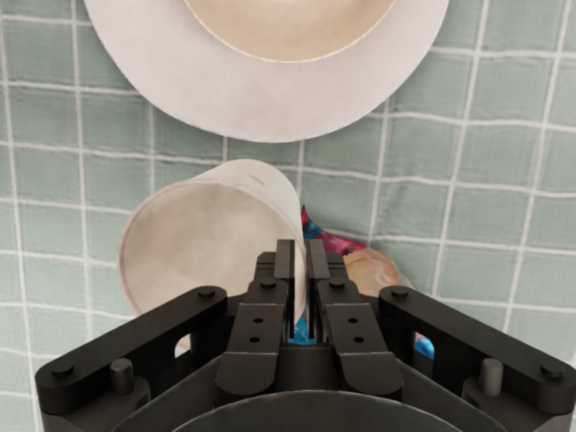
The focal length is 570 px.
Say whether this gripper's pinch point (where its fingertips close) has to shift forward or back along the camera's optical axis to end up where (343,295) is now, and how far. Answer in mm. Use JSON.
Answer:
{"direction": "back", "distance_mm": 45}

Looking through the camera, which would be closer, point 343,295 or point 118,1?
point 343,295

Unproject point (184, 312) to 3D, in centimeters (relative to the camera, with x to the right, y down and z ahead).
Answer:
(-2.9, 2.7, 15.7)

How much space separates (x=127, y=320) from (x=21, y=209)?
0.104m

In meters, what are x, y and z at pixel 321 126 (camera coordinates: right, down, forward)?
(0.019, -0.050, 0.314)

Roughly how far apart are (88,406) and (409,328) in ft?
0.291

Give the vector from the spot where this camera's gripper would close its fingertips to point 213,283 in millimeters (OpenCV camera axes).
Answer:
(-39, 11, 48)

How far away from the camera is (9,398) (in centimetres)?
43.0

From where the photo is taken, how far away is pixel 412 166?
340mm

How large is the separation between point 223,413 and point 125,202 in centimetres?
30.8

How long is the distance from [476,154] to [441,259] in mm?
69

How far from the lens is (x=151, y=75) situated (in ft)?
1.050

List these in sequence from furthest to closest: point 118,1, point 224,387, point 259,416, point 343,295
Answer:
point 118,1, point 343,295, point 224,387, point 259,416

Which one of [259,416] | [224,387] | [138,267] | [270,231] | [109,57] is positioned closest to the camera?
[259,416]

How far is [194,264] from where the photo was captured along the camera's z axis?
0.857 feet

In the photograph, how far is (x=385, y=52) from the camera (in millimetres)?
305

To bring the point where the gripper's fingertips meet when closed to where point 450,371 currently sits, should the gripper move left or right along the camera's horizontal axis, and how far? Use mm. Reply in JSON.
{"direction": "right", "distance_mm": 38}

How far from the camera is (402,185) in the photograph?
0.345 m

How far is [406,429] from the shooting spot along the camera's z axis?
0.078m

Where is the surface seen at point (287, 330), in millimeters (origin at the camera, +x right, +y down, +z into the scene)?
(0, 35, 175)

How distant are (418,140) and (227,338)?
21.2cm

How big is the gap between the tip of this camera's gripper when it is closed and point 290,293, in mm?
31

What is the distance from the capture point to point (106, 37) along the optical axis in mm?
312

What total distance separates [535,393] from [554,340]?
0.879 feet

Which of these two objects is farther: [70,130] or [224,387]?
[70,130]

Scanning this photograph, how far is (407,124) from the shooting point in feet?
1.103

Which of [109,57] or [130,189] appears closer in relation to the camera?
[109,57]
